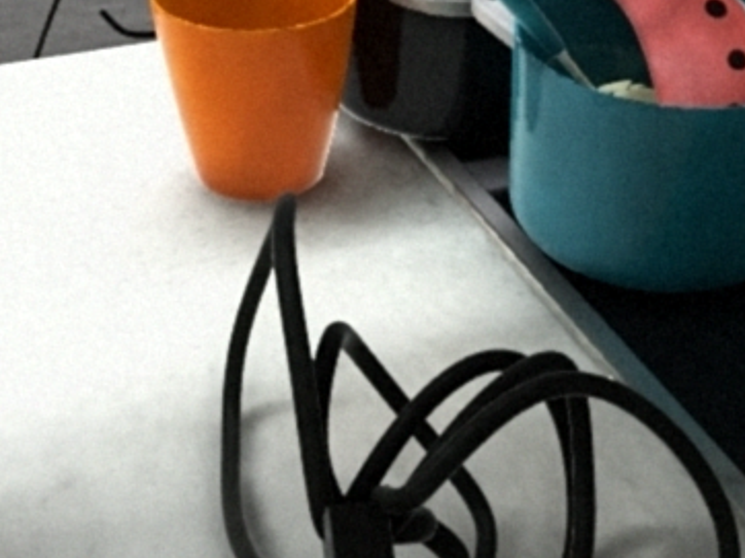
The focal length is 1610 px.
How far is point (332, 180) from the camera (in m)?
0.64
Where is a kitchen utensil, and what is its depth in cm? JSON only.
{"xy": [552, 42], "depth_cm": 55.7}
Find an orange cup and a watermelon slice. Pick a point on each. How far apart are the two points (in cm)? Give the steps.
Orange cup: at (241, 42), depth ≈ 57.5 cm
Watermelon slice: at (698, 38), depth ≈ 57.7 cm
Gap across the image ≈ 16.3 cm
Depth gap = 57.7 − 57.5 = 0.2 cm
Distance = √(gap across the image² + depth gap²) = √(16.3² + 0.2²) = 16.3 cm
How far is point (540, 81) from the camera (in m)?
0.55
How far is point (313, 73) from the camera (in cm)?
59.3
